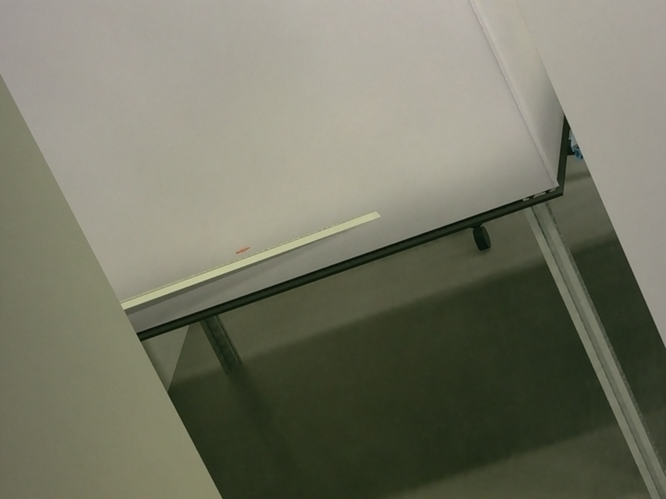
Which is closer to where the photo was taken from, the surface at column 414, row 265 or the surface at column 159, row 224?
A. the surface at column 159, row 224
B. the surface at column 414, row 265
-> A
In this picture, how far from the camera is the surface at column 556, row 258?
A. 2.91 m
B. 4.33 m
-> B
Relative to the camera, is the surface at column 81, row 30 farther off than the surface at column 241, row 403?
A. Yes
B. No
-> B
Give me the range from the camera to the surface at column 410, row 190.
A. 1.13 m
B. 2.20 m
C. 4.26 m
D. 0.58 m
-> C
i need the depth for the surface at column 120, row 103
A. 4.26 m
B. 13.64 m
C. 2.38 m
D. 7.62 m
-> A
